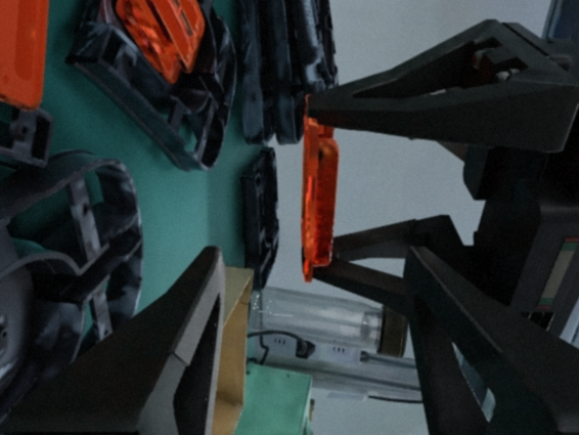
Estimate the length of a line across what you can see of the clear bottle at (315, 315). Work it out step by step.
Actual size ≈ 5.9 cm
Opposite edges: (311, 341), (319, 294)
Size in pixels = sqrt((319 - 311)^2 + (341 - 294)^2) = 48 px
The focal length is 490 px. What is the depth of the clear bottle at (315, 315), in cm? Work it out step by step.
Depth = focal length * actual size / size in pixels = 490 * 5.9 / 48 = 60.2 cm
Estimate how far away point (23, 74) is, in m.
0.147
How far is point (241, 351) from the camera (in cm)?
48.9
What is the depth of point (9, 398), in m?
0.182
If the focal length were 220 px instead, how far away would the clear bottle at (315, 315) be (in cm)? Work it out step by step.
Depth = focal length * actual size / size in pixels = 220 * 5.9 / 48 = 27.0 cm
